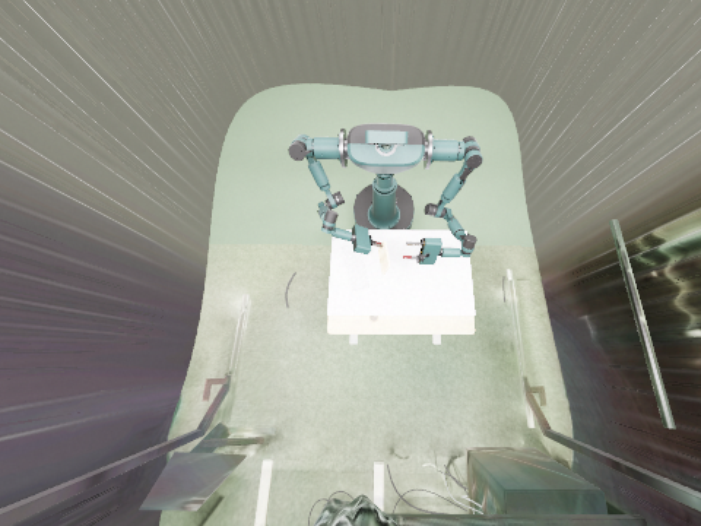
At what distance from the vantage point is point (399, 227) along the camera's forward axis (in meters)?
2.12

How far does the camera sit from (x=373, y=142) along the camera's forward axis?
1017 mm

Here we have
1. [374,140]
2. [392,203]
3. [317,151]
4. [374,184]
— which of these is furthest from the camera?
[392,203]

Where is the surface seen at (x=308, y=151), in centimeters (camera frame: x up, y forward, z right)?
(48.8, 127.0, -18.0)

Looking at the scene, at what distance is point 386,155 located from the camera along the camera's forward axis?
1195 millimetres

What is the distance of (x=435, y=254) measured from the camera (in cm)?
125.6

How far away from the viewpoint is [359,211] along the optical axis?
219.6 centimetres

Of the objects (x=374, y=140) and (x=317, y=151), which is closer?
(x=374, y=140)

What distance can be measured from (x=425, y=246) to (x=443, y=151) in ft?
1.40

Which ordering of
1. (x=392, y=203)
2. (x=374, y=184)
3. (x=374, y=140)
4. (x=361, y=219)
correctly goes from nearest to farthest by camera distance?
(x=374, y=140)
(x=374, y=184)
(x=392, y=203)
(x=361, y=219)

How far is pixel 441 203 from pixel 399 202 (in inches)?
32.48

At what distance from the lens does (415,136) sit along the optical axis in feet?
3.81

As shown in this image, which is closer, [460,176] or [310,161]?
[460,176]

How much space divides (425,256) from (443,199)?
32.0 cm

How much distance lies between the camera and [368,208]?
2197 mm

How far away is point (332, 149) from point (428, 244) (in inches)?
23.39

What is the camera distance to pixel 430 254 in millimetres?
1259

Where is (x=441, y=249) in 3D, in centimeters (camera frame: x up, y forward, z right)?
(6.4, 127.1, 42.0)

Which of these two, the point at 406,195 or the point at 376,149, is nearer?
the point at 376,149

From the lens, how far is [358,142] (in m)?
1.19

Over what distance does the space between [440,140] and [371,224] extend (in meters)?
0.99

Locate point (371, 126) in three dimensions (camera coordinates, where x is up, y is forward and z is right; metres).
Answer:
(0.567, 1.175, 0.087)

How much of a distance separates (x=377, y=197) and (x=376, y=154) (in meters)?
0.63
